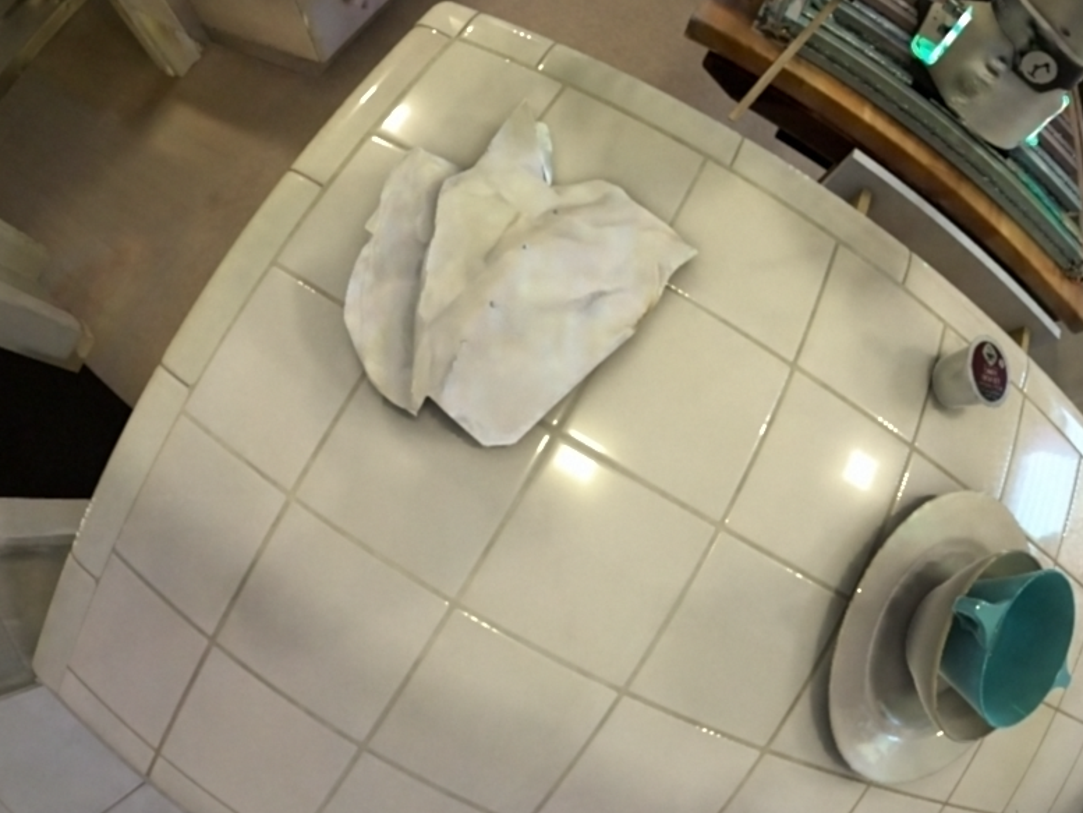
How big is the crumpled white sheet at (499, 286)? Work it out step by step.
Real size ≈ 15.5 cm
Edges: (384, 185), (592, 369)
Size in the image = √((592 - 384)² + (369 - 185)²) = 278 px
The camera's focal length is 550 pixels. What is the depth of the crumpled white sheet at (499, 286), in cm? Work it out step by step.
Distance from the camera = focal length · real size / size in the image = 550 · 15.5 / 278 = 30.7 cm
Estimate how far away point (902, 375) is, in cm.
31.4
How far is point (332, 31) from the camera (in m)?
1.26
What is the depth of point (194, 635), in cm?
27.4
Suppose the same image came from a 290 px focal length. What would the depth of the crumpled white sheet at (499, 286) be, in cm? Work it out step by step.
Distance from the camera = focal length · real size / size in the image = 290 · 15.5 / 278 = 16.2 cm
